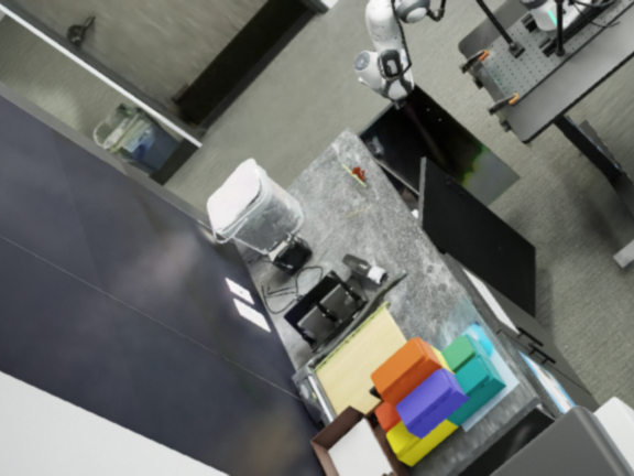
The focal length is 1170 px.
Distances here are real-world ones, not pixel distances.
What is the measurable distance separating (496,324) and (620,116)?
136.9cm

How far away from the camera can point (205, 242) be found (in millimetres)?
4171

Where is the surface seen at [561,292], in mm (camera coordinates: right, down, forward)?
(922, 205, 4426)

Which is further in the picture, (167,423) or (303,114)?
(303,114)

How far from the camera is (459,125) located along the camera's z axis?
4403mm

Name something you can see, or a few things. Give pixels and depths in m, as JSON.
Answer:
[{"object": "black desk accessory", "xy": [331, 318], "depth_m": 3.827}, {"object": "open cabinet door", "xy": [450, 226], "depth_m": 4.016}, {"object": "blue toy brick", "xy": [436, 397], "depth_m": 3.260}, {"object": "letter tray", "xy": [345, 420], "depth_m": 3.484}, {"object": "orange toy brick", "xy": [414, 370], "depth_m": 3.292}]

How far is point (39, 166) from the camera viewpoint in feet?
11.543

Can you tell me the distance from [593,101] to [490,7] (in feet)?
2.963

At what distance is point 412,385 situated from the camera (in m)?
3.324

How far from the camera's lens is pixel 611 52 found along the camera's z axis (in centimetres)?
370.6

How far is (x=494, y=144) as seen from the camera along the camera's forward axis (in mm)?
5002

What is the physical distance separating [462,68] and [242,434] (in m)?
1.587

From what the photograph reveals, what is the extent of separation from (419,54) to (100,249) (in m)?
2.623

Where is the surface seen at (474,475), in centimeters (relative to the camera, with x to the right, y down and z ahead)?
(45.4, 68.2, 337.1)

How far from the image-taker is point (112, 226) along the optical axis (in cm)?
361.5

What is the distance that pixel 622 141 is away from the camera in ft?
14.963

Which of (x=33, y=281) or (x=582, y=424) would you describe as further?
(x=33, y=281)
